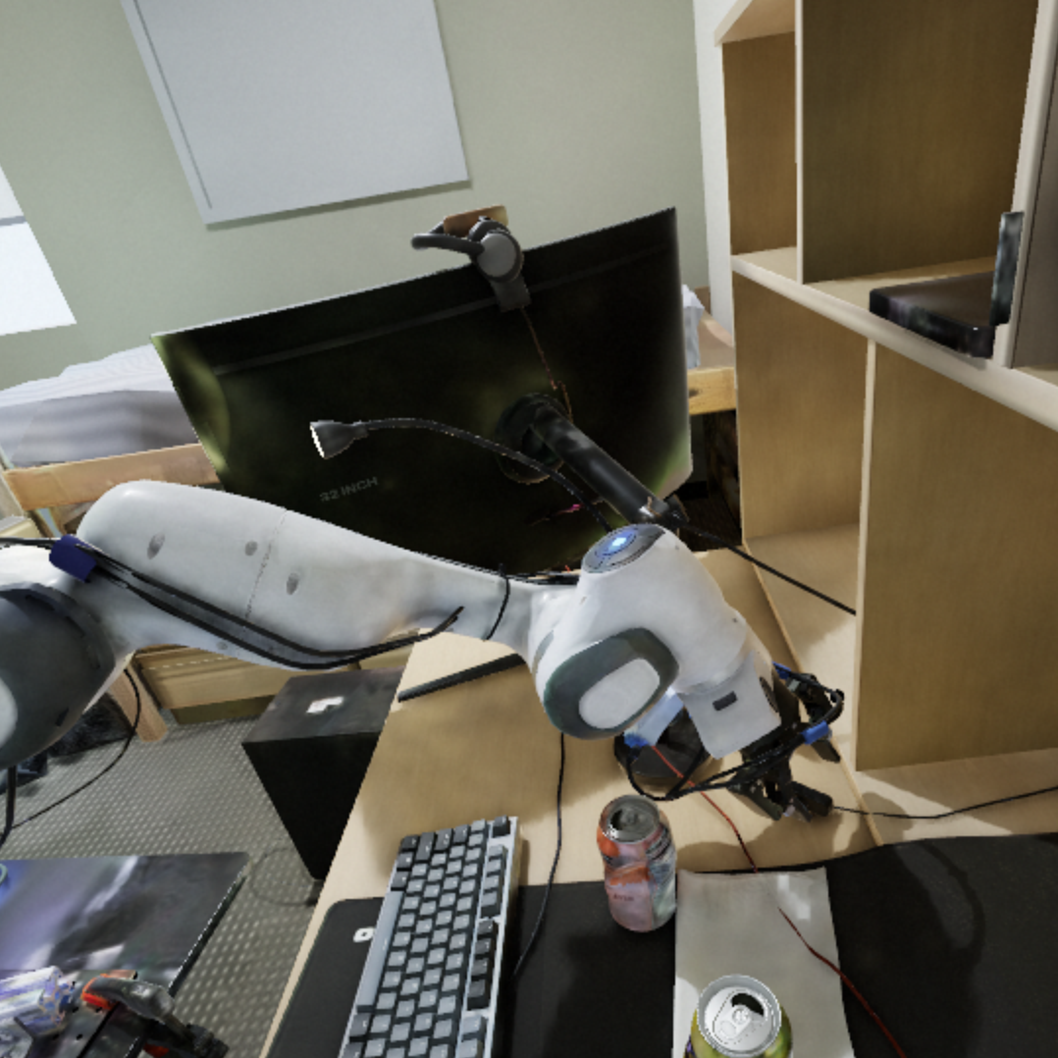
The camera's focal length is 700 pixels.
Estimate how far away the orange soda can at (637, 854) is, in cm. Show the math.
Physical size ≈ 12.4 cm
Edges: (627, 795), (651, 930)
Size in pixels = √((651 - 627)² + (930 - 795)²) = 137 px
Distance from the camera = focal length · physical size / size in pixels = 700 · 12.4 / 137 = 63.4 cm
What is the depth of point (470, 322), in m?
0.834
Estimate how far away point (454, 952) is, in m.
0.620
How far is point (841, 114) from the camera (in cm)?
62.5
